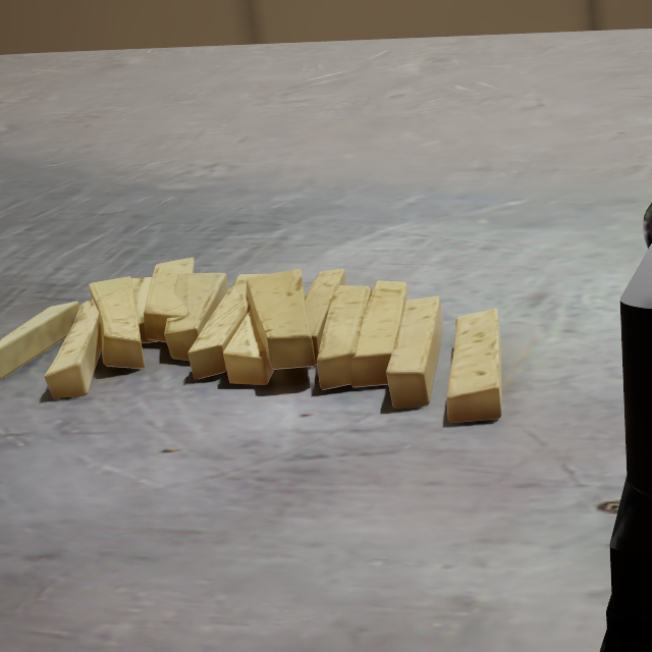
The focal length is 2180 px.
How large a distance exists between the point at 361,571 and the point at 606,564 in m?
0.058

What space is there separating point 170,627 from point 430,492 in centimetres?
8.5

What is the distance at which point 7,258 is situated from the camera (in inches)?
30.90

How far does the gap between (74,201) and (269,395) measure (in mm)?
244

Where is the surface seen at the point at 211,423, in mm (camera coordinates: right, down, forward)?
(-32, 27, 612)

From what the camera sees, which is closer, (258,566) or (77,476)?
(258,566)

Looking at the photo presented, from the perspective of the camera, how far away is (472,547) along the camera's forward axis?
1.697 feet

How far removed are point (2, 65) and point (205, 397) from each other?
50.9 cm

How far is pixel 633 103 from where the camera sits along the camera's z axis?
881 millimetres

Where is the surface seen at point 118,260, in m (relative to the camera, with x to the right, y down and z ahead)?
(-0.073, -0.023, 0.766)

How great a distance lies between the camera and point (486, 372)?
597mm

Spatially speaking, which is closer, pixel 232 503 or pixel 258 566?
pixel 258 566

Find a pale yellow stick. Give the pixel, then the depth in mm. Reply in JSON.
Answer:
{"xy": [119, 317], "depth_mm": 676}

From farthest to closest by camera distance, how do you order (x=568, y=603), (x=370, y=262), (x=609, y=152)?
(x=609, y=152) > (x=370, y=262) > (x=568, y=603)

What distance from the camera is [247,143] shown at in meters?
0.896

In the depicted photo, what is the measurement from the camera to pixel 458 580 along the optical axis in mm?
502

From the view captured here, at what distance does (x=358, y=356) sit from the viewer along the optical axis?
621 millimetres

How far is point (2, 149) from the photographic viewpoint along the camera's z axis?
36.88 inches
